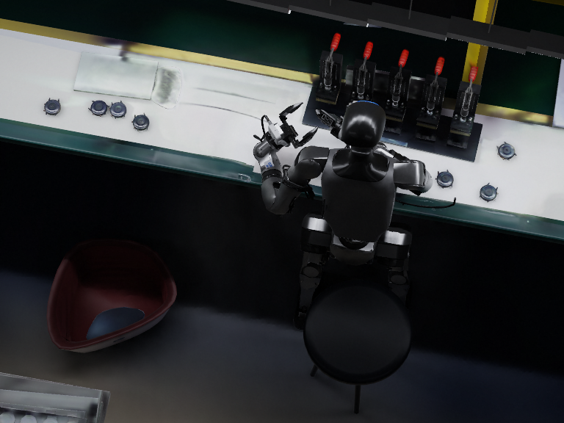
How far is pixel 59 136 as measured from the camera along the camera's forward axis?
4.56 meters

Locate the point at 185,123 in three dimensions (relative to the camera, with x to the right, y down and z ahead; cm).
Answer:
(-29.2, -26.7, 457.9)

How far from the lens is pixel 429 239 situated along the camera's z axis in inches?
206.01

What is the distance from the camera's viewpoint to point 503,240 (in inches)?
205.86

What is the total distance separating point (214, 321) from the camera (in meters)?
5.11

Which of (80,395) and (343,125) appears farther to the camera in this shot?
(80,395)

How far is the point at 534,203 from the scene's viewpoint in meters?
4.46

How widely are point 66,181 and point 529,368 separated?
1.73 meters

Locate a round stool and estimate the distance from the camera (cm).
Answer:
(362, 346), 463.5 cm

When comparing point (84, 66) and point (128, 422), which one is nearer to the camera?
point (84, 66)

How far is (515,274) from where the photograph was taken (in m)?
5.18

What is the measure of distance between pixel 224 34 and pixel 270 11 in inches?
6.51

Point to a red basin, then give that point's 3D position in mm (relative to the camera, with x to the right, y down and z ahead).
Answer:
[95, 272], at (-639, 207, 5181)

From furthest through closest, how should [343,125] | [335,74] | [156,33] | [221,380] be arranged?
[221,380] → [156,33] → [335,74] → [343,125]

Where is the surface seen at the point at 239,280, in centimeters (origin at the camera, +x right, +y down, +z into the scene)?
(-14.4, 23.7, 517.2)

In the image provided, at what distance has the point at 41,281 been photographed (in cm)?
517.5

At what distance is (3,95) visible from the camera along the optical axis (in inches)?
181.98

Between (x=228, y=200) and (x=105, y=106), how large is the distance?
837mm

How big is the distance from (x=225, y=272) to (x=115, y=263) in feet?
1.23
